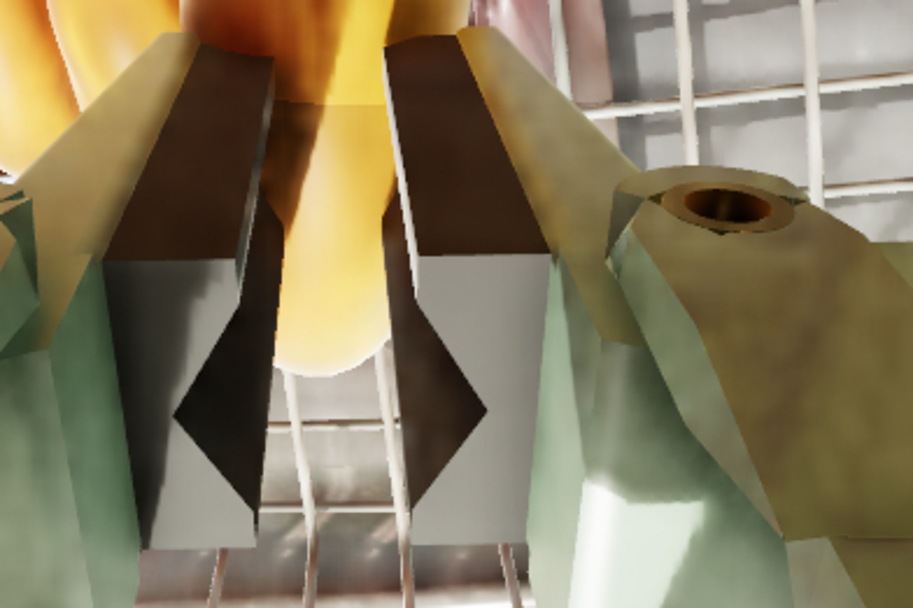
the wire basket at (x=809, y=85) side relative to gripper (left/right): right
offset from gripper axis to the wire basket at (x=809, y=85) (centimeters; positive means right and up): (11.5, -3.6)
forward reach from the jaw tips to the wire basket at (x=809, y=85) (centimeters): 13.8
